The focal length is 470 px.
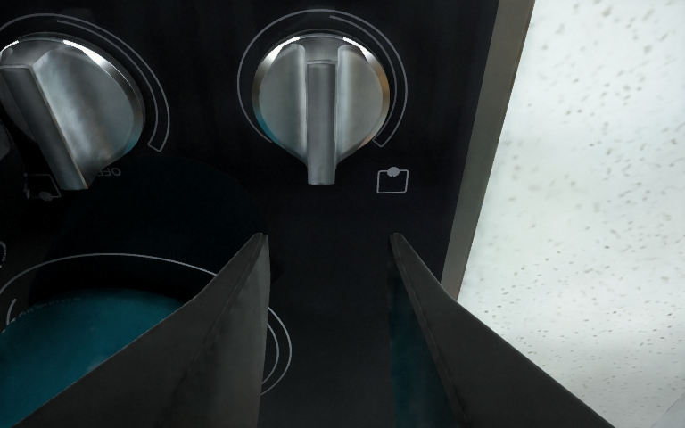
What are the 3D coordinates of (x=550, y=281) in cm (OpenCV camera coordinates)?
(9.7, 3.1, 22.0)

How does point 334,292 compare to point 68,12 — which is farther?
point 334,292

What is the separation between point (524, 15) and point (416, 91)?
0.036 m

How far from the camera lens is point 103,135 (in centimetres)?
14.5

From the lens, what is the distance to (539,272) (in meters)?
0.216

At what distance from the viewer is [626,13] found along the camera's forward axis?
138 millimetres

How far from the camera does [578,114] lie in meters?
0.161

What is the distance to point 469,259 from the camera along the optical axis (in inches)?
8.20

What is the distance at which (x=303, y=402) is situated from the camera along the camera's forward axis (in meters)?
0.281

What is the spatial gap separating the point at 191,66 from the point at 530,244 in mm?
152

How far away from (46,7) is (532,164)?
161 millimetres

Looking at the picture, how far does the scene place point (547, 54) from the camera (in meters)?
0.146

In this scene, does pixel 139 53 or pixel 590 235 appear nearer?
pixel 139 53

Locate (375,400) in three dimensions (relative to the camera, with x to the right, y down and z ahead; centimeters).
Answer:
(1.9, 11.2, 28.3)

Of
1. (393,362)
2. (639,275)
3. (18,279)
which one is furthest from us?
(639,275)

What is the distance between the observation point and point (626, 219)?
195mm

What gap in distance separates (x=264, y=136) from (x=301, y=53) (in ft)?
0.122
